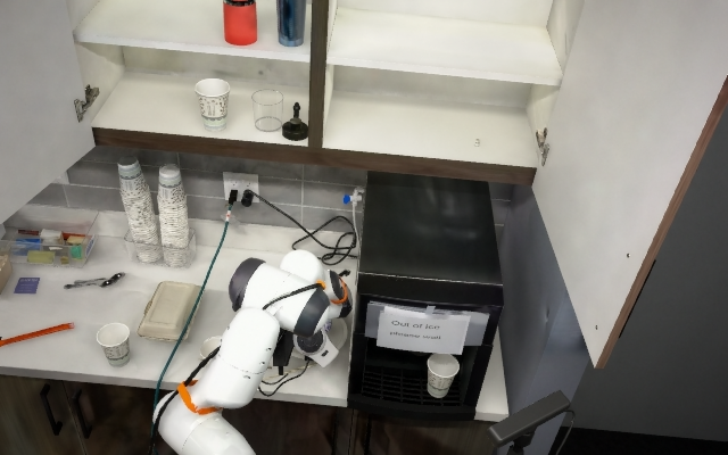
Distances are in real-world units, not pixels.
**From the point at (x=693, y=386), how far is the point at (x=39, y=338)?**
2.43 m.

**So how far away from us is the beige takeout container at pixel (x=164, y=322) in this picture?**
2.07 m.

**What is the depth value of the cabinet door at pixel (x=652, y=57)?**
1.18 m.

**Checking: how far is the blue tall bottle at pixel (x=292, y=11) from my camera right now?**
1.60 m.

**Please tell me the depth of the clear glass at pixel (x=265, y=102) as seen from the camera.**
1.85 m.

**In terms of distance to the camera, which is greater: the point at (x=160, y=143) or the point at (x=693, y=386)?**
The point at (x=693, y=386).

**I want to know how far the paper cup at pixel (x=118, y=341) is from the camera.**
2.04 m.

